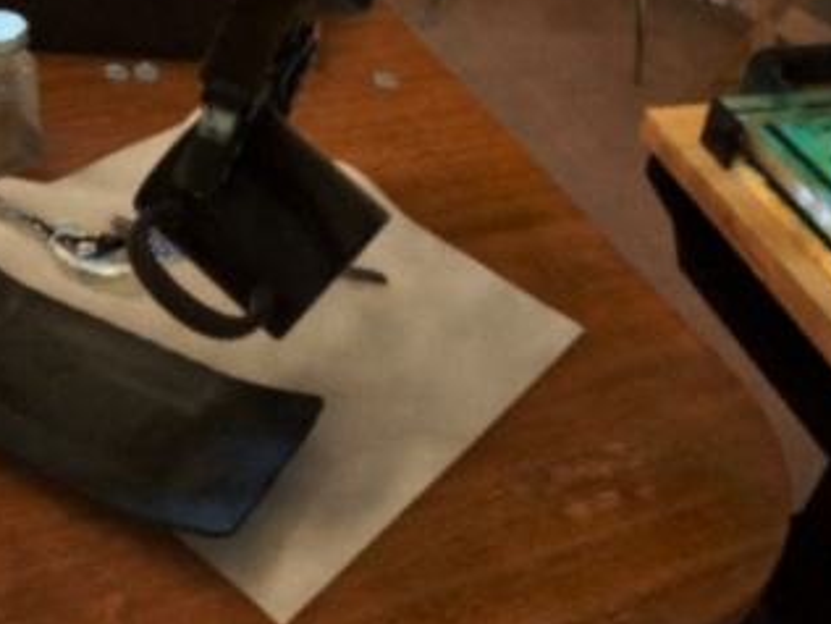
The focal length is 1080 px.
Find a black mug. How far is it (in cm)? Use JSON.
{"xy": [268, 190], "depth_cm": 48.9}
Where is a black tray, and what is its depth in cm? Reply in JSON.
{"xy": [116, 452], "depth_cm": 55.2}
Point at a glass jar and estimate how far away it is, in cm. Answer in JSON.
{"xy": [14, 100], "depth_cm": 71.7}
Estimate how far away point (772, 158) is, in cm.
73.1
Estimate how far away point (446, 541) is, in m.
0.543
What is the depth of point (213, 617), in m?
0.496
